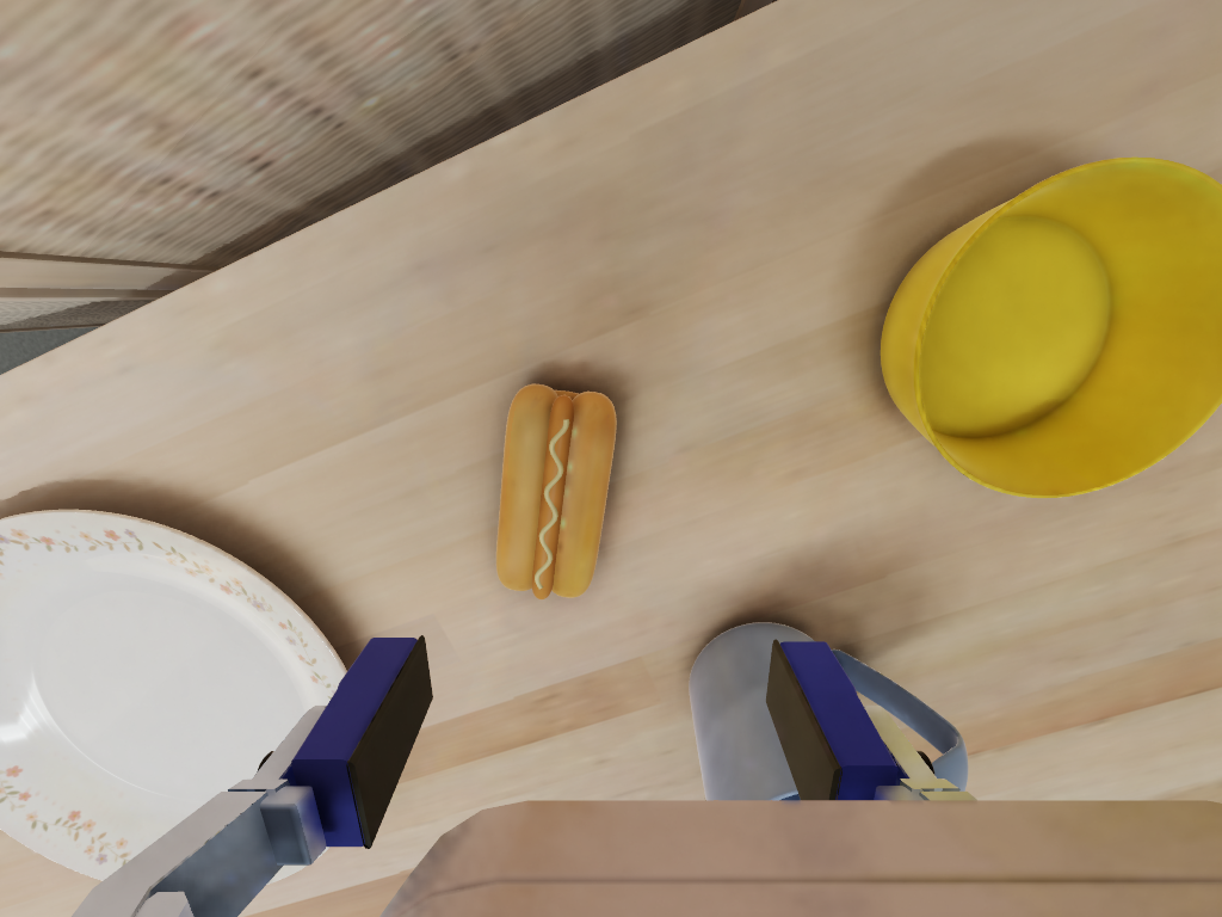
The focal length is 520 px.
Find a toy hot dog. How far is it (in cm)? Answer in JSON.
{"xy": [555, 541], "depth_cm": 24.0}
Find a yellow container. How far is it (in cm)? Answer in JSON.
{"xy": [980, 331], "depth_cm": 22.9}
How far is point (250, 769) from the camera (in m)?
0.316
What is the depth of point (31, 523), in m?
0.248
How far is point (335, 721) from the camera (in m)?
0.093
